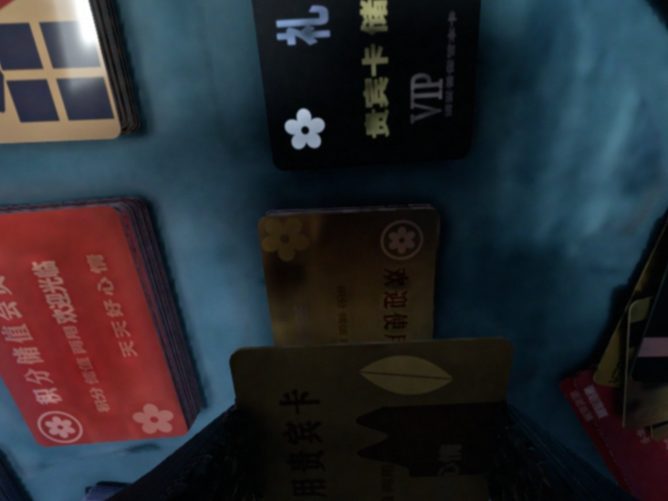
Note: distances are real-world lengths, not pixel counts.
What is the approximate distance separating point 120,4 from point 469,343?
0.118m

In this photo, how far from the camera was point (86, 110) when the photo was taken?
10.5 centimetres

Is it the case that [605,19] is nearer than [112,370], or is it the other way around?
[605,19]

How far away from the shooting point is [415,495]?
0.091 m

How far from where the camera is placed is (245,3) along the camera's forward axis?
0.105 m

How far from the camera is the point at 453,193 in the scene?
0.124 metres

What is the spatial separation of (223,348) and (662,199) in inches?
6.17

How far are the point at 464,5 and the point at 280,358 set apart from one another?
91mm

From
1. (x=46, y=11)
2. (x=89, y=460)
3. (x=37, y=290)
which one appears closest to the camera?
(x=46, y=11)

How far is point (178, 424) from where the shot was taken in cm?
14.2

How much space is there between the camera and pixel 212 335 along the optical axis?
145mm

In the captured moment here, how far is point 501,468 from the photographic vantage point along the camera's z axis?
0.077 meters

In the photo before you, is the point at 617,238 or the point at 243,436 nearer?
the point at 243,436

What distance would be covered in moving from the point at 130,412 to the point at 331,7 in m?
0.141

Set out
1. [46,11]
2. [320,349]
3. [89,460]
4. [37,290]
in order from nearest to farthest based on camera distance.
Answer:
[320,349], [46,11], [37,290], [89,460]

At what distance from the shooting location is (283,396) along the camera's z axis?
3.12 inches

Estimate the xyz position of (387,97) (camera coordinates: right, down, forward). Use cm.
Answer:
(1.4, -3.9, 10.3)

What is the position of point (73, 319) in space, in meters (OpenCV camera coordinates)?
(-0.080, 0.021, 0.125)

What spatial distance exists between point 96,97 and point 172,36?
0.025 metres

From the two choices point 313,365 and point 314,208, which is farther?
point 314,208

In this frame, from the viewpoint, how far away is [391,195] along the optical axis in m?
0.125

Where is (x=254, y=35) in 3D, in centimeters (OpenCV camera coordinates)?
(-2.1, -5.7, 10.7)

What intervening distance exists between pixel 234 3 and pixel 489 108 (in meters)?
0.075
